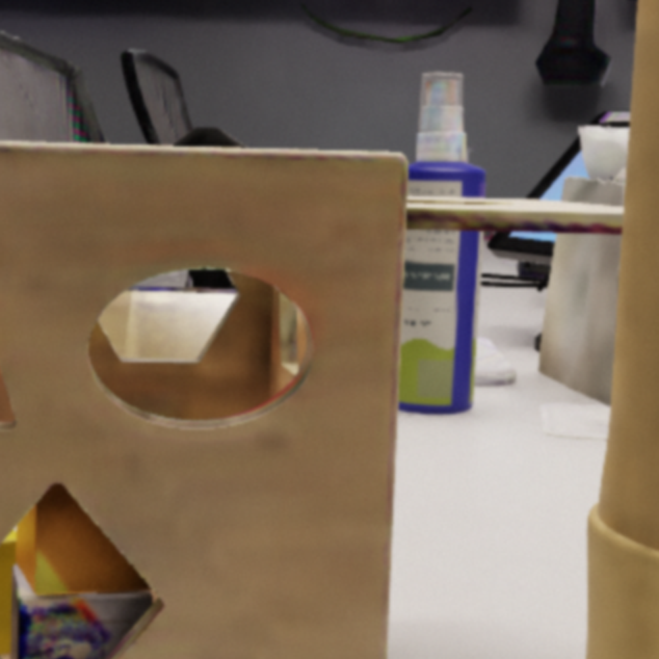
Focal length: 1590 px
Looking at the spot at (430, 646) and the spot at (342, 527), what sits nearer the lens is the spot at (342, 527).
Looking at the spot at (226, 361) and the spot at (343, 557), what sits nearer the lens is the spot at (343, 557).
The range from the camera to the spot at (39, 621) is 33 centimeters.
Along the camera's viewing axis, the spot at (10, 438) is 31 centimeters out.
